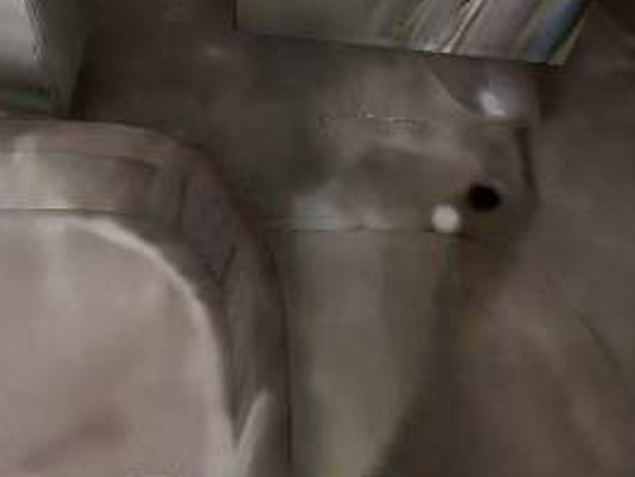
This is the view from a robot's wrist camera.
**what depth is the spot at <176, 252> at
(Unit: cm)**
Approximately 22.3 centimetres.

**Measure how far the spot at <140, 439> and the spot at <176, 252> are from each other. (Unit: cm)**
Approximately 4.9 centimetres.

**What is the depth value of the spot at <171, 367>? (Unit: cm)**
Approximately 21.0 centimetres.

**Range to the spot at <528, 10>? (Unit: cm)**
Approximately 26.8 centimetres.

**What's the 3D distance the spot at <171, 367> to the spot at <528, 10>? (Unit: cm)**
Approximately 15.5 centimetres.

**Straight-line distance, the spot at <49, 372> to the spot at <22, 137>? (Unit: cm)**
Approximately 5.8 centimetres.

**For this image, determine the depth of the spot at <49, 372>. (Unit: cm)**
Approximately 20.6 centimetres.

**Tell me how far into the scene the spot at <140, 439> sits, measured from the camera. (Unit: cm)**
Approximately 20.1 centimetres.

